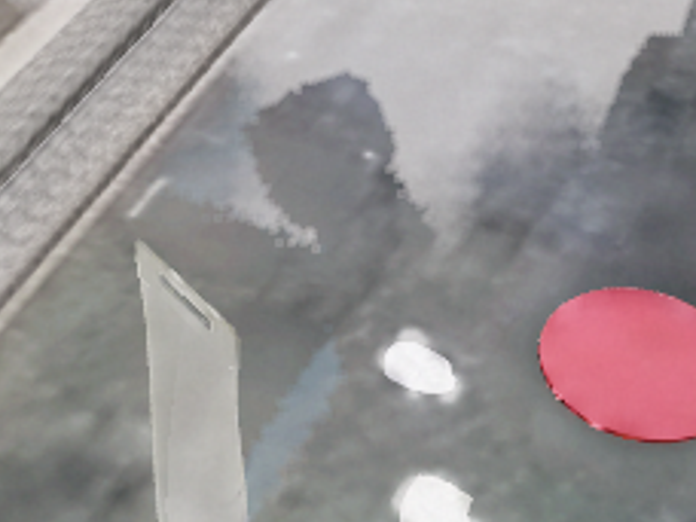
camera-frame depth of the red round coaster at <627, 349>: 594 millimeters
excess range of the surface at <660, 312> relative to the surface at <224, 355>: 227 millimeters
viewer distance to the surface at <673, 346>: 597 millimeters
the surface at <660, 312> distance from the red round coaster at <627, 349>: 30 millimeters
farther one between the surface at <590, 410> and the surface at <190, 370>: the surface at <590, 410>
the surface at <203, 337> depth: 390 millimeters
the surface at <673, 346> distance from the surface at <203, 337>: 282 millimeters
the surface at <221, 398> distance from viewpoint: 396 millimeters
